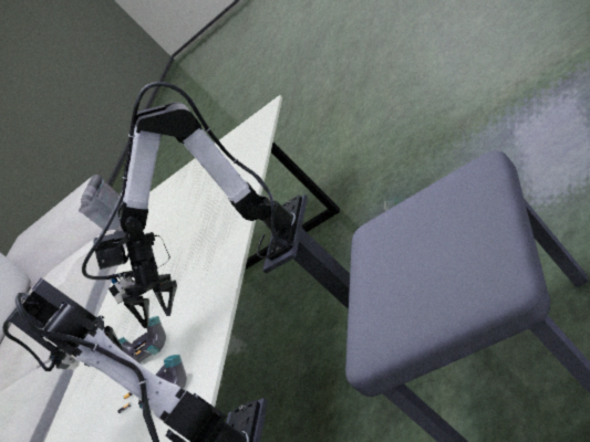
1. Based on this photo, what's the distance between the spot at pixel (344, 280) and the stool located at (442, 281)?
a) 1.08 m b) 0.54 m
b
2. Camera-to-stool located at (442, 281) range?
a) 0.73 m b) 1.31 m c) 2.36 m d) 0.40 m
b
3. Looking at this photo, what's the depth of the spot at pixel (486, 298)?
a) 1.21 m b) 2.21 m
a
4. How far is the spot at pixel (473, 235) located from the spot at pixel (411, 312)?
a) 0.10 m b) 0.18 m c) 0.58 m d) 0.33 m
b
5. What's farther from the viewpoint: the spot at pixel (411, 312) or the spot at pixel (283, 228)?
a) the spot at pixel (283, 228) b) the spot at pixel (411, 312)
a
